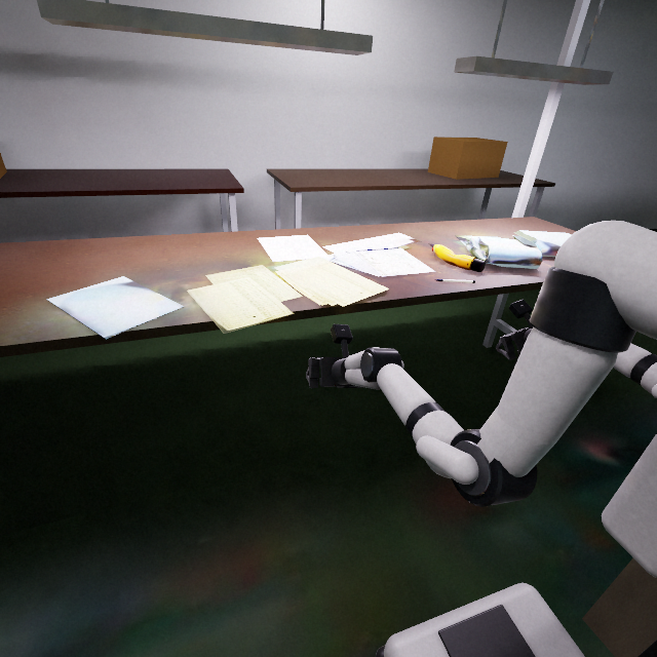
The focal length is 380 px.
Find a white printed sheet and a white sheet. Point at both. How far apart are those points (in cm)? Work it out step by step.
White printed sheet: pixel (398, 265), depth ≈ 135.5 cm
White sheet: pixel (276, 253), depth ≈ 140.6 cm
Gap across the image ≈ 44.6 cm
Depth gap = 140.6 - 135.5 = 5.1 cm
Straight-line distance = √(gap across the image² + depth gap²) = √(44.6² + 5.1²) = 44.9 cm
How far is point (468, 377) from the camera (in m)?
2.19
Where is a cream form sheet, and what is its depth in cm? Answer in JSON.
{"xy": [347, 283], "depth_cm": 118.2}
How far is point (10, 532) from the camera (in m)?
1.30
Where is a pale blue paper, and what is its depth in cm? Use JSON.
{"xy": [116, 310], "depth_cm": 97.8}
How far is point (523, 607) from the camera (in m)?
1.01
